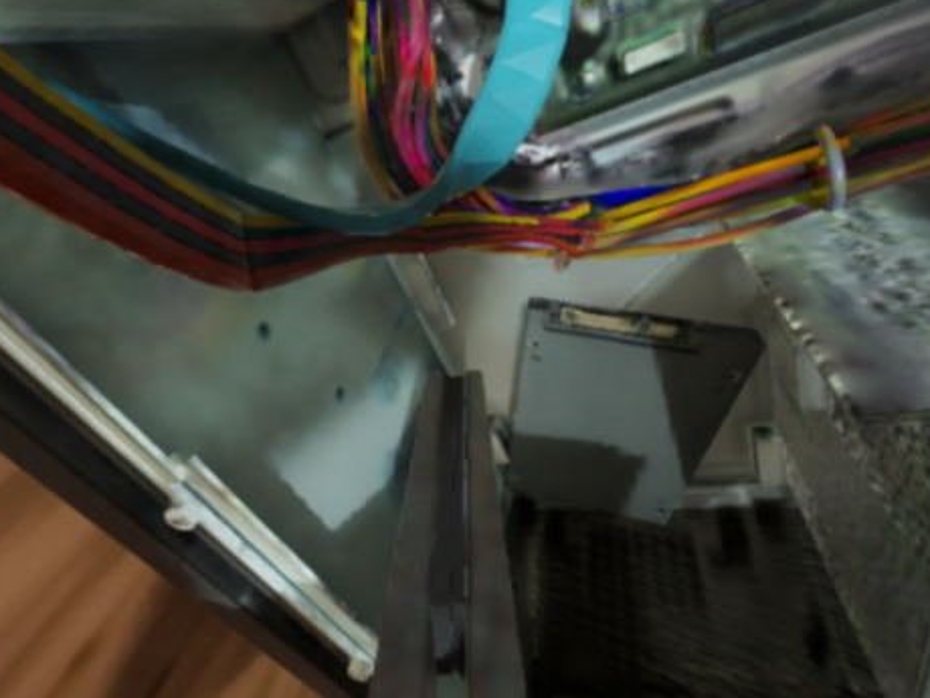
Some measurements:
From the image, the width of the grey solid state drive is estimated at 0.071 m.
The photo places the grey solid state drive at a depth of 0.148 m.
